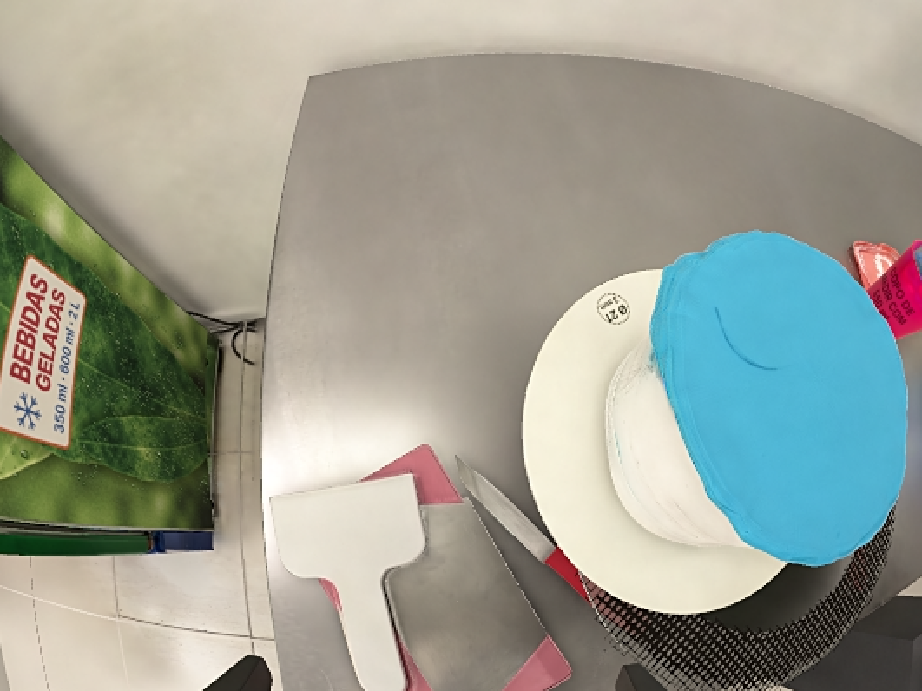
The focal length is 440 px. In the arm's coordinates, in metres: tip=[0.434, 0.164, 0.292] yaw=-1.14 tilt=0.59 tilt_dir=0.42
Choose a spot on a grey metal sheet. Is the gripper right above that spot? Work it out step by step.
Grey metal sheet: pixel (476, 658)
Spot straight below the gripper: (457, 573)
Offset right in the picture ≈ 0.013 m
Offset up in the picture ≈ -0.067 m
Picture right, in the arm's axes = (cos(yaw), sin(yaw)) = (cos(-1.14), sin(-1.14)) = (0.418, -0.909)
Picture up, in the arm's axes = (-sin(yaw), cos(yaw)) = (0.909, 0.418)
Move = offset right × picture right + offset up × picture up = 0.013 × (0.418, -0.909) + (-0.067) × (0.909, 0.418) = (-0.055, -0.040) m
Target = tip + move = (0.434, 0.164) + (-0.055, -0.040) = (0.379, 0.124) m
Length of the move = √((-0.055)² + (-0.040)²) = 0.068 m
Lined up (within 0.02 m)? 0.068 ≥ 0.02, so no
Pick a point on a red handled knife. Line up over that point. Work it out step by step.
Red handled knife: pixel (532, 539)
Spot straight below the gripper: (457, 573)
Offset right in the picture ≈ 0.054 m
Offset up in the picture ≈ 0.025 m
Picture right, in the arm's axes = (cos(yaw), sin(yaw)) = (cos(-1.14), sin(-1.14)) = (0.418, -0.909)
Picture up, in the arm's axes = (-sin(yaw), cos(yaw)) = (0.909, 0.418)
Move = offset right × picture right + offset up × picture up = 0.054 × (0.418, -0.909) + 0.025 × (0.909, 0.418) = (0.045, -0.039) m
Target = tip + move = (0.434, 0.164) + (0.045, -0.039) = (0.479, 0.125) m
Length of the move = √(0.045² + (-0.039)²) = 0.060 m
Lined up already (within 0.02 m)? 0.060 ≥ 0.02, so no
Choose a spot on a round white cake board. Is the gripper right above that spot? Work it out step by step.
Round white cake board: pixel (582, 514)
Spot straight below the gripper: (457, 573)
Offset right in the picture ≈ 0.067 m
Offset up in the picture ≈ 0.042 m
Picture right, in the arm's axes = (cos(yaw), sin(yaw)) = (cos(-1.14), sin(-1.14)) = (0.418, -0.909)
Picture up, in the arm's axes = (-sin(yaw), cos(yaw)) = (0.909, 0.418)
Move = offset right × picture right + offset up × picture up = 0.067 × (0.418, -0.909) + 0.042 × (0.909, 0.418) = (0.066, -0.043) m
Target = tip + move = (0.434, 0.164) + (0.066, -0.043) = (0.500, 0.121) m
Length of the move = √(0.066² + (-0.043)²) = 0.079 m
Lined up (within 0.02 m)? 0.079 ≥ 0.02, so no
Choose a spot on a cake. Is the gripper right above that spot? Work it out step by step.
Cake: pixel (754, 346)
Spot straight below the gripper: (457, 573)
Offset right in the picture ≈ 0.114 m
Offset up in the picture ≈ 0.097 m
Picture right, in the arm's axes = (cos(yaw), sin(yaw)) = (cos(-1.14), sin(-1.14)) = (0.418, -0.909)
Picture up, in the arm's axes = (-sin(yaw), cos(yaw)) = (0.909, 0.418)
Move = offset right × picture right + offset up × picture up = 0.114 × (0.418, -0.909) + 0.097 × (0.909, 0.418) = (0.136, -0.063) m
Target = tip + move = (0.434, 0.164) + (0.136, -0.063) = (0.570, 0.101) m
Length of the move = √(0.136² + (-0.063)²) = 0.150 m
Lined up (within 0.02 m)? 0.150 ≥ 0.02, so no
